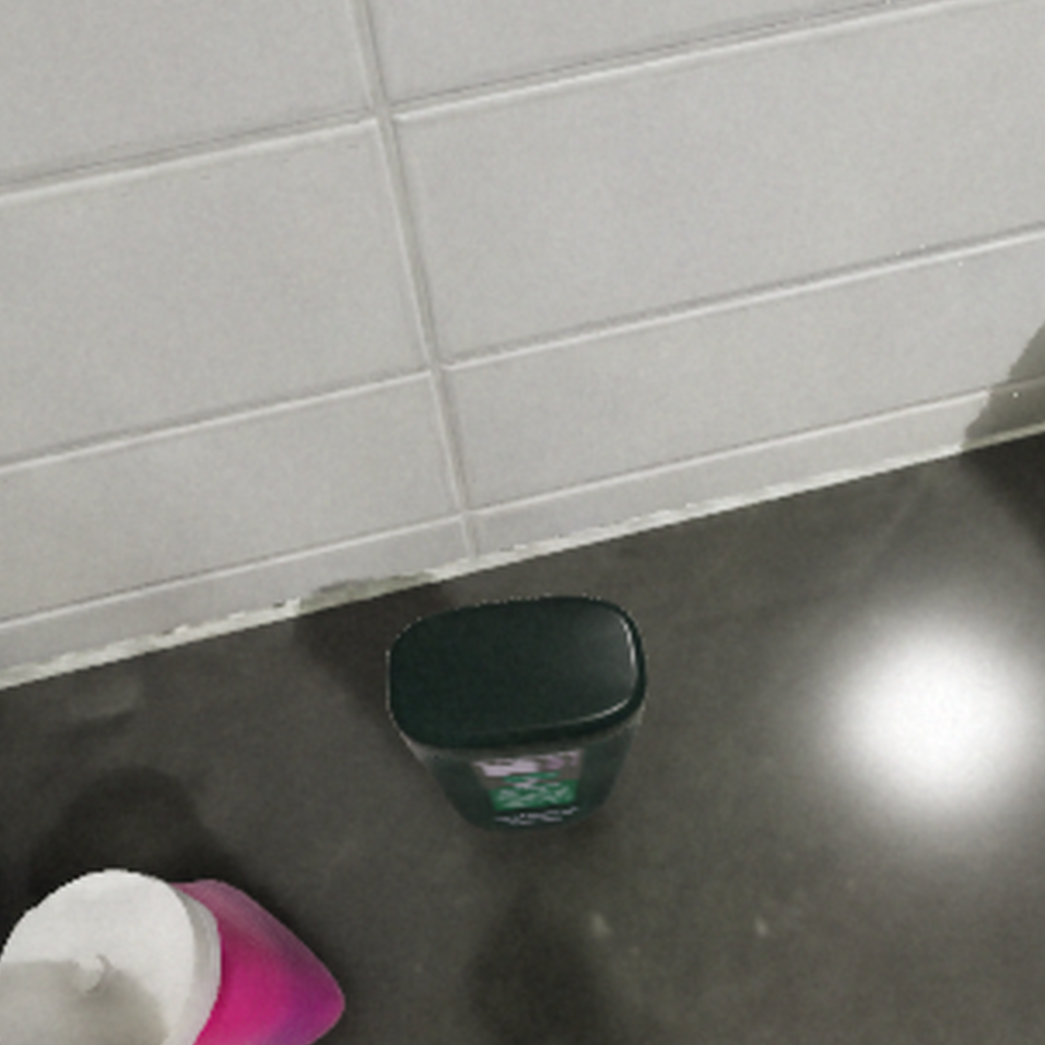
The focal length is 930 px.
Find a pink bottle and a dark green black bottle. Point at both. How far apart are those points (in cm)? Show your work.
Pink bottle: at (170, 991), depth ≈ 17.7 cm
Dark green black bottle: at (515, 674), depth ≈ 16.4 cm
Gap across the image ≈ 9.1 cm
Depth gap = 17.7 − 16.4 = 1.3 cm
Distance = √(gap across the image² + depth gap²) = √(9.1² + 1.3²) = 9.2 cm
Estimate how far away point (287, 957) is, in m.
0.231
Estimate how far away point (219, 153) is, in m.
0.167
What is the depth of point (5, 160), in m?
0.158
